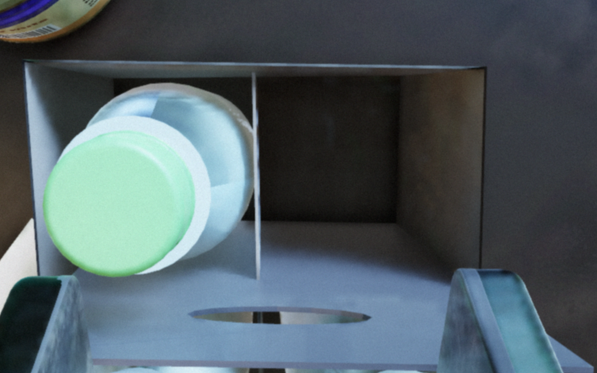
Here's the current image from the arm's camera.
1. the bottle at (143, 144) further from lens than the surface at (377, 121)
no
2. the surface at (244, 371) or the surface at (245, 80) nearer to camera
surface at (244, 371)
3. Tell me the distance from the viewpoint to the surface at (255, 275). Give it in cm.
19.9
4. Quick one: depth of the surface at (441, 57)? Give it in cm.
29.6
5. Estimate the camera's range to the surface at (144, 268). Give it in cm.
13.4
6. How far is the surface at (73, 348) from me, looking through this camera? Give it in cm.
8.4
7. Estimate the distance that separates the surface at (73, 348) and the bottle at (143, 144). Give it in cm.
5.5
